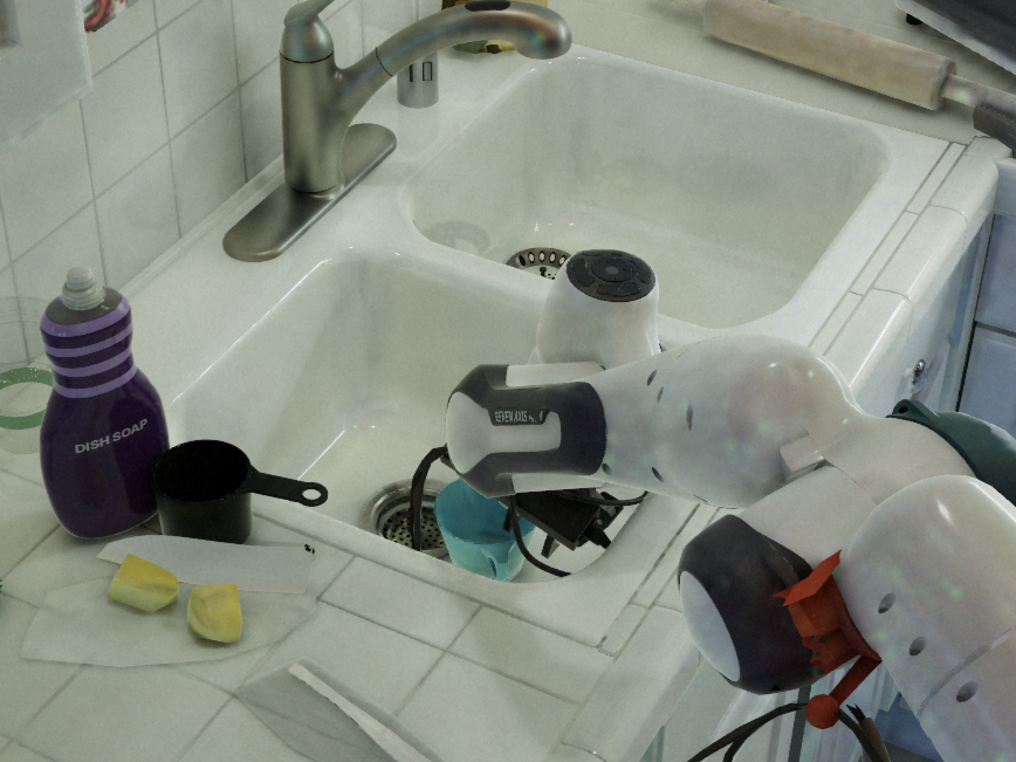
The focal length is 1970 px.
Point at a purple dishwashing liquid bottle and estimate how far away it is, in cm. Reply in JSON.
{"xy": [112, 447], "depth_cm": 149.5}
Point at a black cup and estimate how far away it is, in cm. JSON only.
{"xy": [185, 486], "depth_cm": 155.8}
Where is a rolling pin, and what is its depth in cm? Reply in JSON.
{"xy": [856, 66], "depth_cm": 205.4}
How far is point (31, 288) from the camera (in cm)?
166.5
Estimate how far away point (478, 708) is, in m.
1.40
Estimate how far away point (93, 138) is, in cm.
167.8
